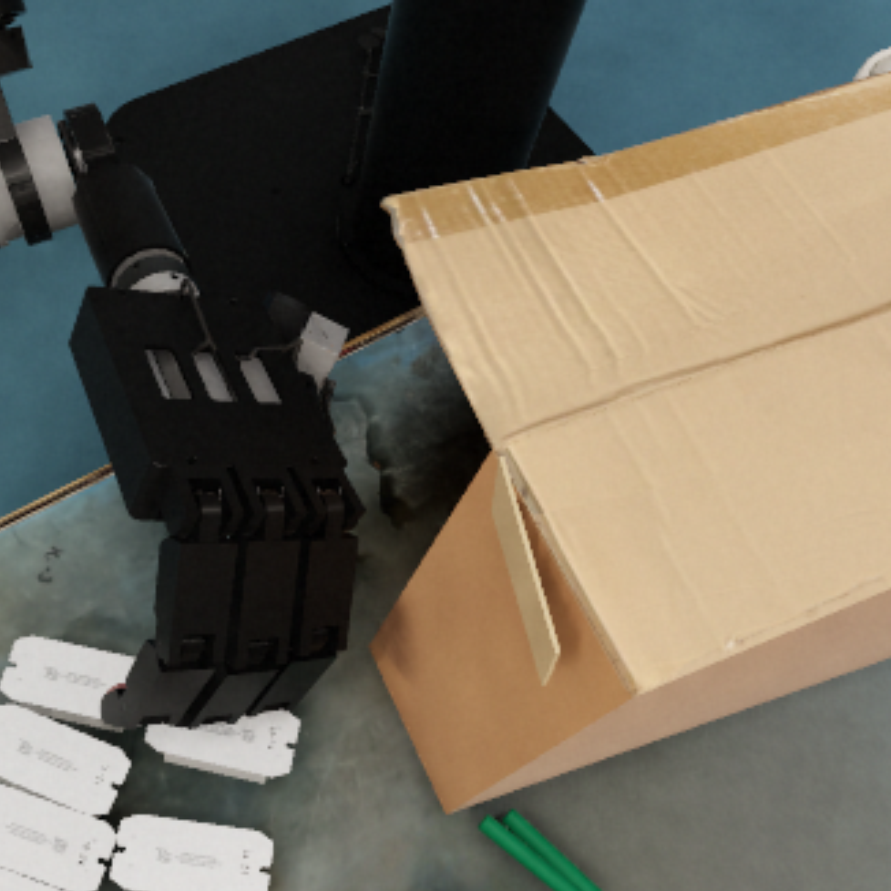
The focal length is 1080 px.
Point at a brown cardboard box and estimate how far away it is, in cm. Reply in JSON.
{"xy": [780, 463], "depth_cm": 42.9}
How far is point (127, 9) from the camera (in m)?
1.983
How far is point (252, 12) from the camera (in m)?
2.005
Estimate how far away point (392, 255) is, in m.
1.177
